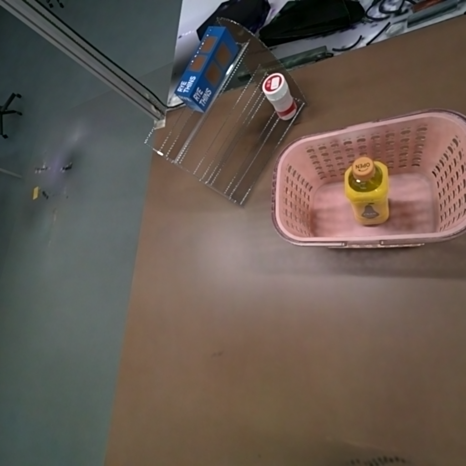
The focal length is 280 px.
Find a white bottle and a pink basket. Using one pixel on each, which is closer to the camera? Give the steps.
White bottle: at (285, 113), depth ≈ 67.6 cm
Pink basket: at (412, 206), depth ≈ 54.0 cm
Comparison: 54.0 < 67.6
Answer: pink basket
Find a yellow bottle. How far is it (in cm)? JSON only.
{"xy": [365, 207], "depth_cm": 47.0}
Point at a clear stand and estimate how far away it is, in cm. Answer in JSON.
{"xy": [185, 130], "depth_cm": 64.5}
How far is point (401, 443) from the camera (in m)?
0.471
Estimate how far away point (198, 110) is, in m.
0.636
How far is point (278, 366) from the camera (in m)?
0.598
